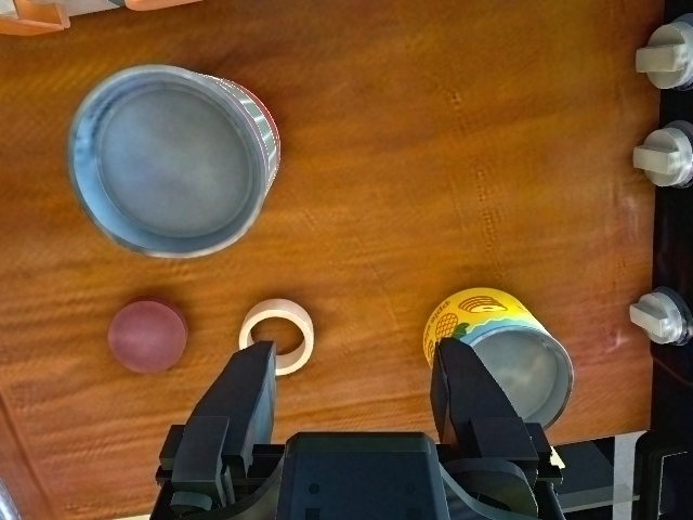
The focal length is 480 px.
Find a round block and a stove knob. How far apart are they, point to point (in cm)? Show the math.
Round block: at (161, 340), depth ~ 26.0 cm
Stove knob: at (657, 325), depth ~ 26.2 cm
Offset in the image plane ~ 27.2 cm
Depth offset = 26.2 - 26.0 = 0.2 cm
Total distance = sqrt(offset in the image plane**2 + depth offset**2) = sqrt(27.2**2 + 0.2**2) = 27.2 cm
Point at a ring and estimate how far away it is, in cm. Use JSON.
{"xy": [300, 317], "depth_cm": 26.0}
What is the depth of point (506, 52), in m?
0.24
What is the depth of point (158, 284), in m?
0.27
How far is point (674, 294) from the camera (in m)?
0.26
